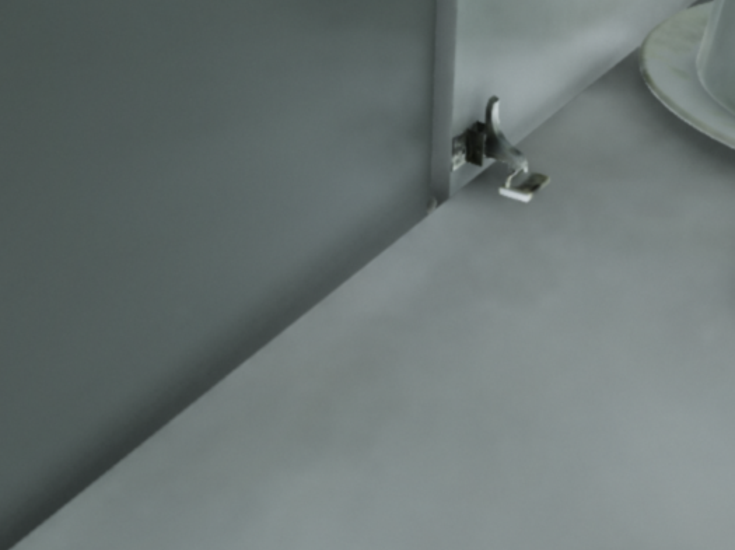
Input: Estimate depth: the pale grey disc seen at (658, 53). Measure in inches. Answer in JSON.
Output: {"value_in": 21.8}
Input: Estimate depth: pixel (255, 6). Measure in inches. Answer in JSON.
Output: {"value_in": 12.8}
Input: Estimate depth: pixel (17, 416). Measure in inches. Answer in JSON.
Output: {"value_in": 11.6}
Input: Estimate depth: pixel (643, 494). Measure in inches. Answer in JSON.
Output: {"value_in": 12.2}
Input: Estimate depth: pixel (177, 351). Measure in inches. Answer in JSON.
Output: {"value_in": 13.7}
